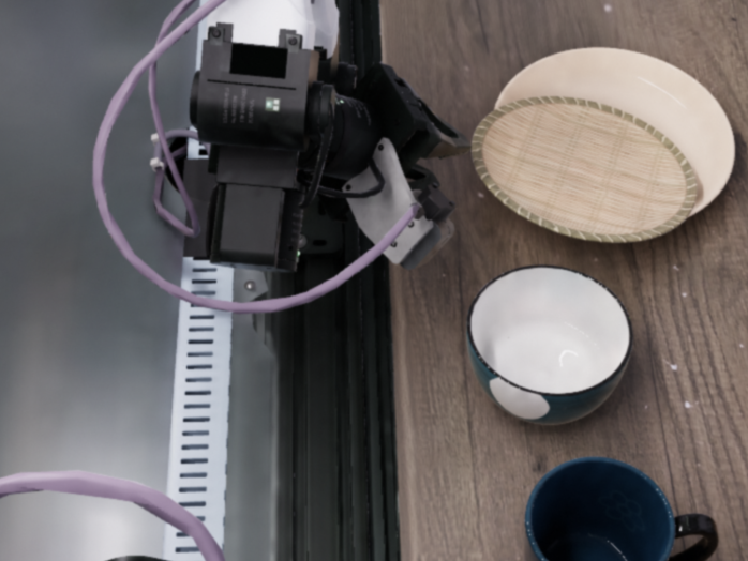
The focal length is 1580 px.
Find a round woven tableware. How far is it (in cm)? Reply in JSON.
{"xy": [588, 147], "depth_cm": 127.9}
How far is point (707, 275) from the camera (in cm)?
122.0
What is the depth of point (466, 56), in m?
1.373
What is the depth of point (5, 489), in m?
0.551
